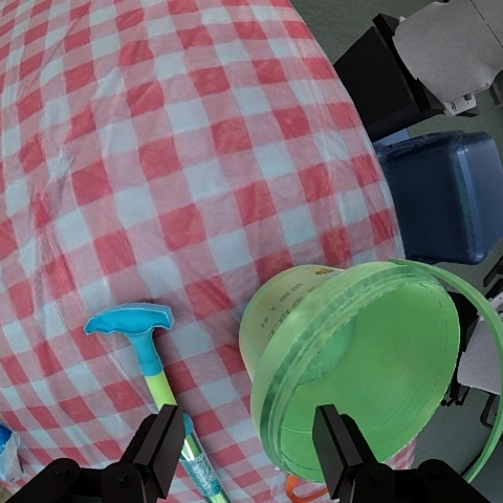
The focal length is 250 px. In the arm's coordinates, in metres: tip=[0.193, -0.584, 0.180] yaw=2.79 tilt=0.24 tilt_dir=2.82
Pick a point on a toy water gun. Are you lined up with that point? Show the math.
Toy water gun: at (119, 320)
Going straight down, the gripper lands at: (216, 330)
Offset right in the image ≈ -0.077 m
Offset up in the image ≈ 0.015 m
Image right, in the arm's axes = (cos(yaw), sin(yaw)) = (cos(2.79), sin(2.79)) = (-0.939, 0.344)
Image up, in the arm's axes = (-sin(yaw), cos(yaw)) = (-0.344, -0.939)
Move = offset right * image right + offset up * image up = -0.077 * (-0.939, 0.344) + 0.015 * (-0.344, -0.939) = (0.067, -0.041) m
New position = tip + move = (0.193, -0.584) + (0.067, -0.041) = (0.260, -0.625) m
Length of the move = sqrt(0.067^2 + (-0.041)^2) = 0.079 m
Lined up (within 0.02 m)? 0.079 >= 0.02, so no
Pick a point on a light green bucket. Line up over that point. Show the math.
Light green bucket: at (350, 363)
Going straight down, the gripper lands at: (216, 330)
Offset right in the image ≈ 0.129 m
Offset up in the image ≈ -0.046 m
Image right, in the arm's axes = (cos(yaw), sin(yaw)) = (cos(2.79), sin(2.79)) = (-0.939, 0.344)
Image up, in the arm's axes = (-sin(yaw), cos(yaw)) = (-0.344, -0.939)
Move = offset right * image right + offset up * image up = 0.129 * (-0.939, 0.344) + (-0.046) * (-0.344, -0.939) = (-0.105, 0.088) m
New position = tip + move = (0.193, -0.584) + (-0.105, 0.088) = (0.088, -0.496) m
Length of the move = sqrt((-0.105)^2 + 0.088^2) = 0.137 m
Lined up before the move (within 0.02 m)? 0.137 >= 0.02, so no
